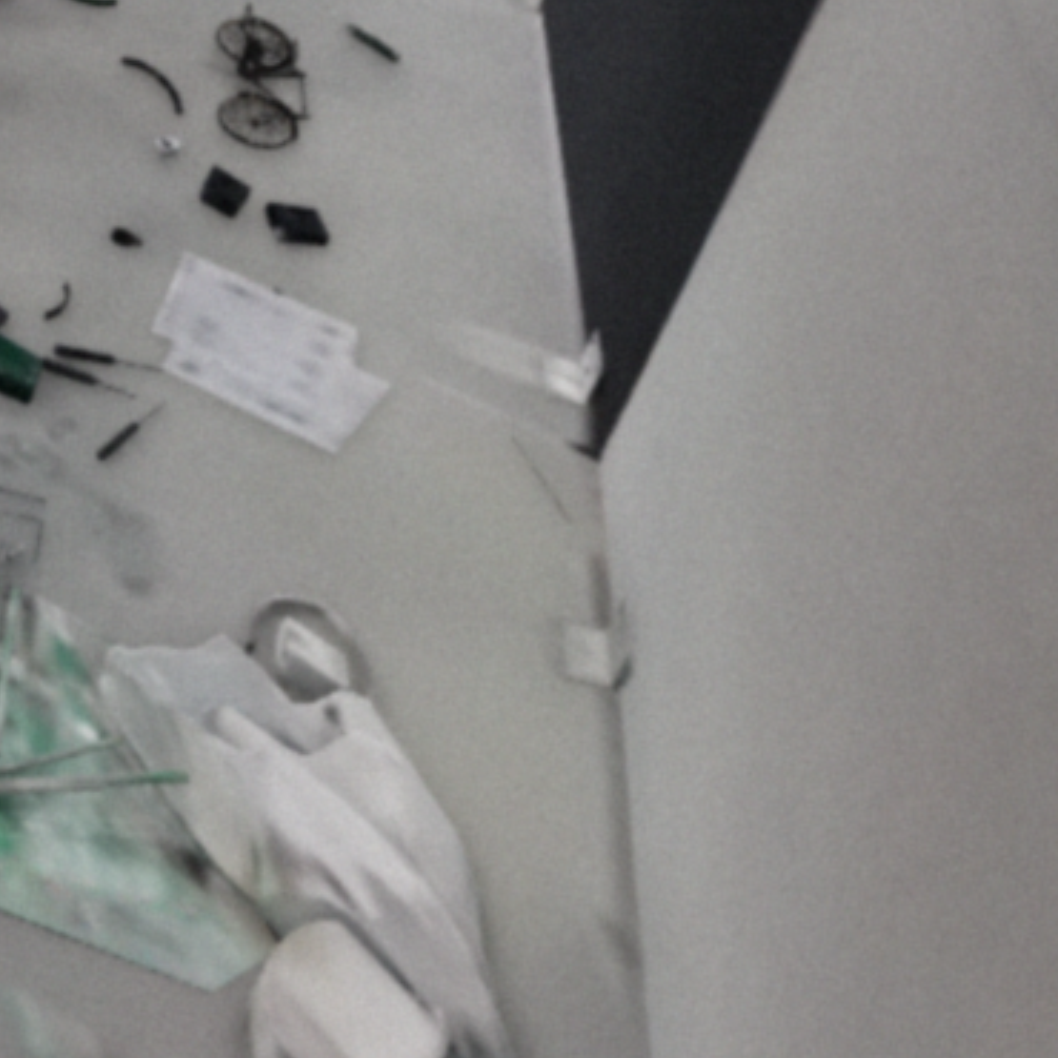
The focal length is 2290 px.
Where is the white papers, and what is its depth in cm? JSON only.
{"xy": [295, 376], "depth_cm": 168.3}
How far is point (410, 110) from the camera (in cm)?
202.2
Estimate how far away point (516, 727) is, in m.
1.467
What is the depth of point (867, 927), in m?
1.065
